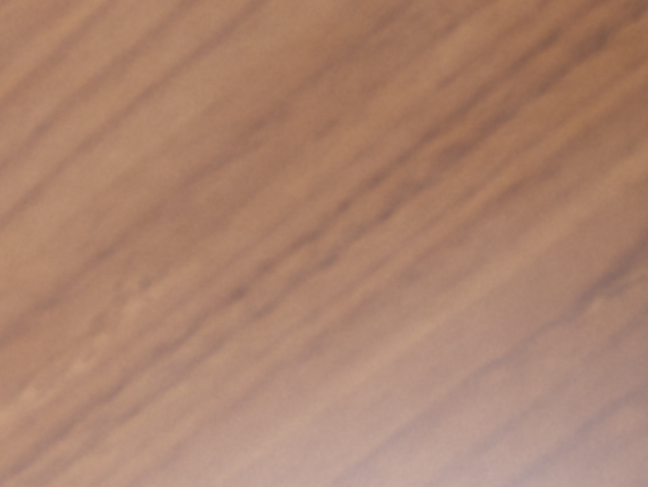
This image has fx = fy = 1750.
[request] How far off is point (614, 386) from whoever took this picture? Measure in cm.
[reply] 25.8 centimetres
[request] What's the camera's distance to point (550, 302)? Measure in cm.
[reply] 26.0 centimetres
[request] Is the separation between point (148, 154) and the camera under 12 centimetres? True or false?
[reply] false
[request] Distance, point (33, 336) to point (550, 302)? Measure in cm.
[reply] 8.2 centimetres
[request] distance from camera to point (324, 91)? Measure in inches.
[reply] 10.5 inches
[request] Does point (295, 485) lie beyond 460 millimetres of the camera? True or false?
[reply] false
